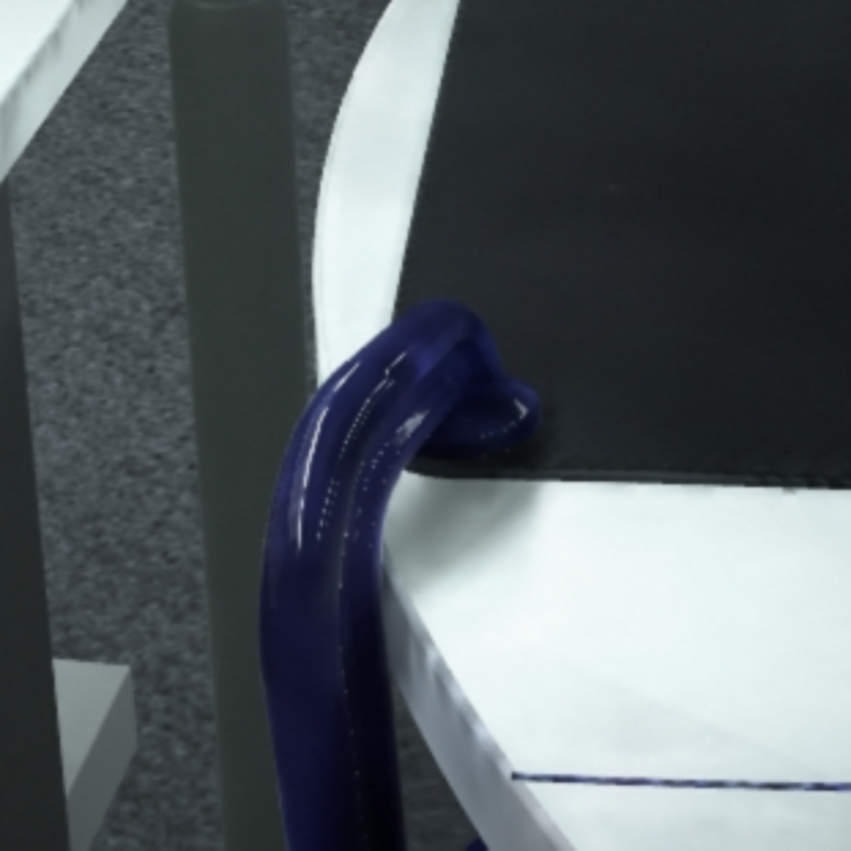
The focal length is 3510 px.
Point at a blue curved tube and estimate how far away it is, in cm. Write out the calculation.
Position in the image: (332, 688)
Endpoints: (285, 842), (455, 301)
Apparent span = √((455 − 285)² + (842 − 301)²) = 567 px
Real span ≈ 11.6 cm
Distance from the camera = focal length × real span ÷ apparent span = 3510 × 11.6 ÷ 567 = 71.8 cm
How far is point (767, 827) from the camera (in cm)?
62.0
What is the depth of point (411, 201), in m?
0.848
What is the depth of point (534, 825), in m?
0.630
